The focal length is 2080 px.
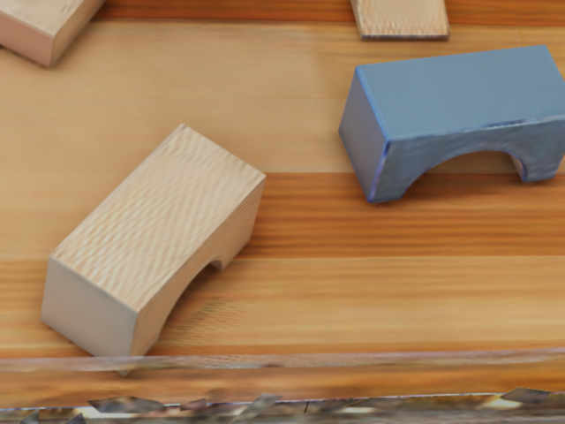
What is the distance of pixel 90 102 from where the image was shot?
24.02 inches

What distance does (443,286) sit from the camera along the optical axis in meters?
0.590

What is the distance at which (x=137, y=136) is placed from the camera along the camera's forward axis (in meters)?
0.605

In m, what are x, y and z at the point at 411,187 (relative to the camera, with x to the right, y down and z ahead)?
(0.038, -0.007, 0.611)

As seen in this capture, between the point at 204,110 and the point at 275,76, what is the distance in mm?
28

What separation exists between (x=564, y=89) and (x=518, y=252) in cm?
4.9

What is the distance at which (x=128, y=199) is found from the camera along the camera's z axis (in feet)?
1.807

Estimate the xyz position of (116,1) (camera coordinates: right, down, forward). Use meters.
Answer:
(-0.051, -0.065, 0.638)

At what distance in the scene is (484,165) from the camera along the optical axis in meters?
0.622

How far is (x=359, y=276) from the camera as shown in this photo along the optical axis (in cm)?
58.7

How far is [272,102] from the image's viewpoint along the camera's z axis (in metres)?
0.623

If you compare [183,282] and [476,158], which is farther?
[476,158]

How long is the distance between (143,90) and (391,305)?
10.1 centimetres

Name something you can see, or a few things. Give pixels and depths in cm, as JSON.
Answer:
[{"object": "wooden arch", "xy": [193, 178], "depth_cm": 55.9}, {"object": "blue arch", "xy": [396, 113], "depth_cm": 58.7}]

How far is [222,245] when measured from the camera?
0.563 m

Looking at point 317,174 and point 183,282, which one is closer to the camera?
point 183,282

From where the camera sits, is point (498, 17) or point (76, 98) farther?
point (498, 17)

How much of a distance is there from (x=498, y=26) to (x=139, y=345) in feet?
0.598
